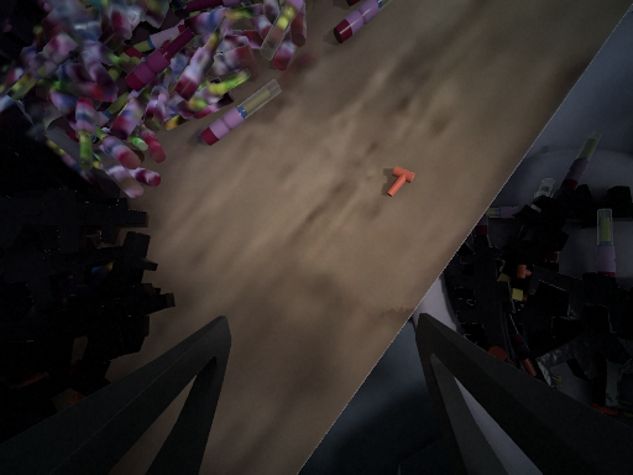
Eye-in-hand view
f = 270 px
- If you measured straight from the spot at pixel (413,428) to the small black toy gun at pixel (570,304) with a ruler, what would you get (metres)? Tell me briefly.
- Estimated: 0.732 meters.
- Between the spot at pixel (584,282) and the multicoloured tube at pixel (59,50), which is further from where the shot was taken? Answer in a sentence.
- The farther one is the spot at pixel (584,282).
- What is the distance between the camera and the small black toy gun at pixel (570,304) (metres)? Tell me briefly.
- 0.198 meters or so.
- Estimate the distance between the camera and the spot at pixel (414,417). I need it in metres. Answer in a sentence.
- It's 0.747 meters away.
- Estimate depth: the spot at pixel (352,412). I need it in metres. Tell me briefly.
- Roughly 0.786 meters.
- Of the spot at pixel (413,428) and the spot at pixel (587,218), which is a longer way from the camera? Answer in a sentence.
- The spot at pixel (413,428) is further away.
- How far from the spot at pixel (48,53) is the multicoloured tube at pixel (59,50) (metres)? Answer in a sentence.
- I'd say 0.007 meters.
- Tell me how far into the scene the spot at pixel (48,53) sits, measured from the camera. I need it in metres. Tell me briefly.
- About 0.173 meters.
